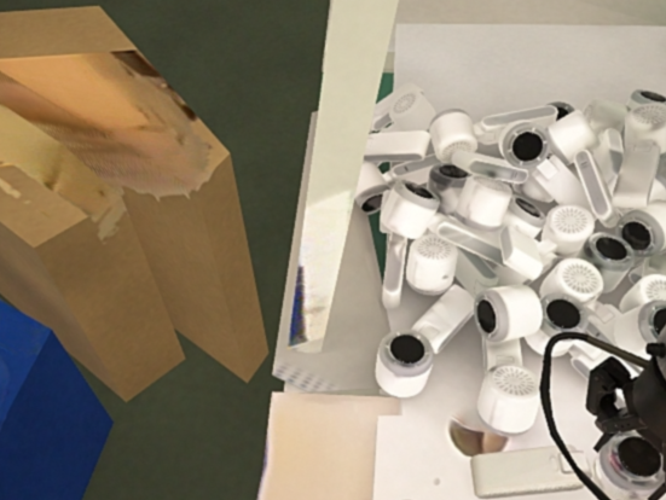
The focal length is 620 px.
### Check if the point at (x=556, y=57) is closer to camera than the white fan seen at (x=521, y=478).
no

### please estimate depth for the point at (x=65, y=360)
I need it in centimeters. Digits only.
125.7

### need distance the point at (x=54, y=472) to the white fan seen at (x=521, y=478)
I need it in centimeters. Digits only.
103.6

### how far between the point at (x=556, y=57) and the point at (x=65, y=360)
I need it in centimeters. Digits only.
110.3

### What's the distance to the point at (x=456, y=102) from the camera position (centimeters)? Digits only.
102.2

### Can you measure the point at (x=504, y=469) to the point at (x=456, y=102) (centimeters)? Digits only.
62.3

